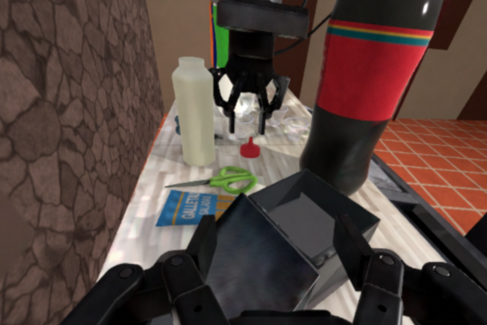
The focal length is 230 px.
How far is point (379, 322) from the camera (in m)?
0.063
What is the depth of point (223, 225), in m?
0.222
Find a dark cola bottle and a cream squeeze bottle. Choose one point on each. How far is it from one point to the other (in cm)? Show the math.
Dark cola bottle: at (378, 68), depth ≈ 22.5 cm
Cream squeeze bottle: at (202, 144), depth ≈ 36.2 cm
Gap in the image plane ≈ 22.0 cm
Depth gap = 36.2 − 22.5 = 13.7 cm
Straight-line distance = √(gap in the image plane² + depth gap²) = √(22.0² + 13.7²) = 25.9 cm
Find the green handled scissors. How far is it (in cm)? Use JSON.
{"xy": [221, 181], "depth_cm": 34.5}
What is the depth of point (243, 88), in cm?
38.0
